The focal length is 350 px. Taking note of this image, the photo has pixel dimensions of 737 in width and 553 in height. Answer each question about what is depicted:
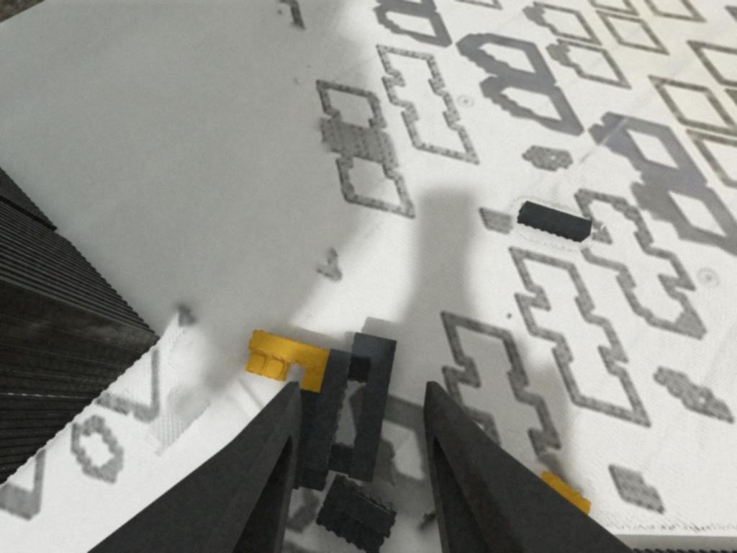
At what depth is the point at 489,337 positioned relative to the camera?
140 mm

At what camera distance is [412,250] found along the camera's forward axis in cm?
15.3

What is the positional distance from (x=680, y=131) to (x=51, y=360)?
11.20 inches

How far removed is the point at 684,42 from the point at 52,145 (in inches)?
13.85

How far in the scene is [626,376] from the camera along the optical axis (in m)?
0.14

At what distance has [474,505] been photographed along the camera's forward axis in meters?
0.06

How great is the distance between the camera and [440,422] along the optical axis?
86mm

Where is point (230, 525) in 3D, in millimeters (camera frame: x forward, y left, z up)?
(56, 22, -40)

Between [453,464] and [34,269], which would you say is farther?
[34,269]

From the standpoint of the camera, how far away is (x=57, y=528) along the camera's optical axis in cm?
11.4

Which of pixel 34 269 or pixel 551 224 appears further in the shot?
pixel 551 224

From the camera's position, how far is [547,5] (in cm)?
21.7

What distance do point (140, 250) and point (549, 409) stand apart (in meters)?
0.18

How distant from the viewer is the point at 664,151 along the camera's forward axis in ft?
0.58

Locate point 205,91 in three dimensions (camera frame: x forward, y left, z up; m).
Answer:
(0.186, 0.087, 0.099)

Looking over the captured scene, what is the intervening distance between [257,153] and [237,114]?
0.092ft
